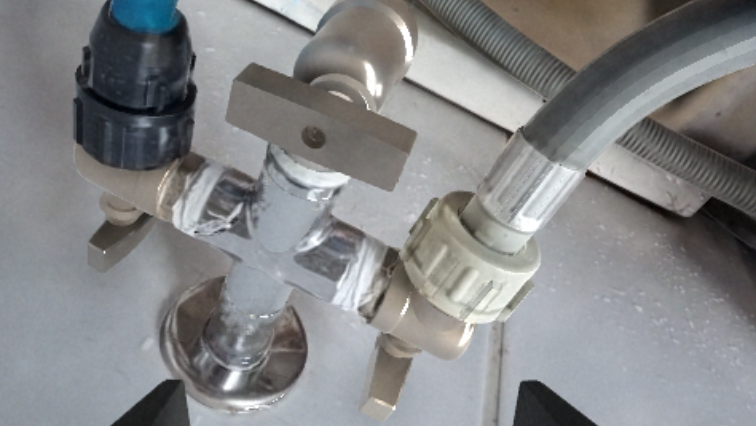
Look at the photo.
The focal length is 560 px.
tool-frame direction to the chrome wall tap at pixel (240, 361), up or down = Down
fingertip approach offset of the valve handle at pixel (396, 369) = 0.07 meters
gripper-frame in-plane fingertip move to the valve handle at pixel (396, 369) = Right by 0.02 meters, down by 0.06 meters
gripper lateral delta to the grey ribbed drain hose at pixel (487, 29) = Right by 0.10 meters
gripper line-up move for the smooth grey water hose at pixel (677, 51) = Right by 0.07 meters, up by 0.05 meters
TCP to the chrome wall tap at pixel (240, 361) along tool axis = 0.08 meters
